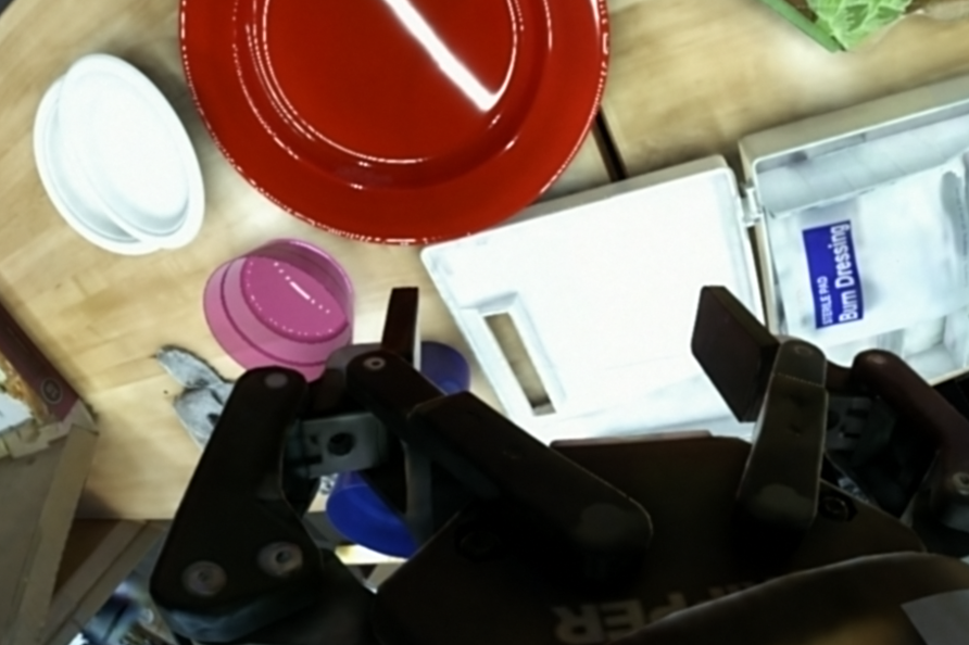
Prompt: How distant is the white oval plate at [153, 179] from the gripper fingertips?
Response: 339 mm

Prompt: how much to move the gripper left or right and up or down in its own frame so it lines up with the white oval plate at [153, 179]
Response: 238 mm to the left, then 18 mm down

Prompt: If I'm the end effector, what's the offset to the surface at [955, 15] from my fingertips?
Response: 271 mm to the right, then 120 mm up, then 122 mm forward

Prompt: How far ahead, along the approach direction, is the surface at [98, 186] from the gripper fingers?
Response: 259 mm

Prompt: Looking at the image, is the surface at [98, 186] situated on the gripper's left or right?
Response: left

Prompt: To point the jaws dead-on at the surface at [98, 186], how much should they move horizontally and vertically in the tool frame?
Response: 299 mm to the left, then 25 mm down

